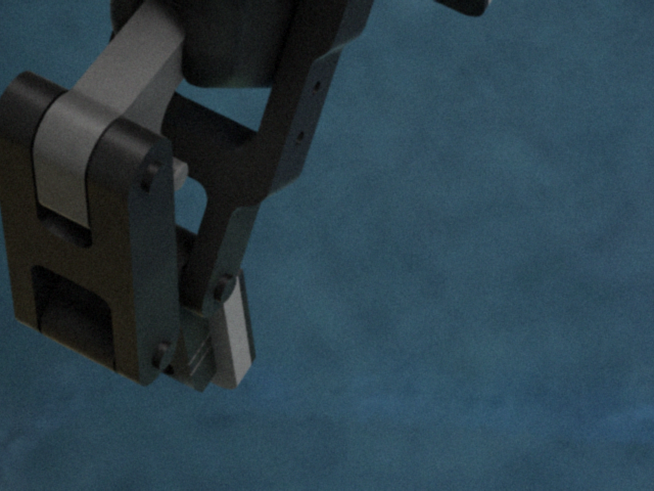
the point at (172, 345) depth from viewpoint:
42.4 cm.
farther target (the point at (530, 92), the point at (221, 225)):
The point at (530, 92).
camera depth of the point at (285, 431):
65.6 cm.
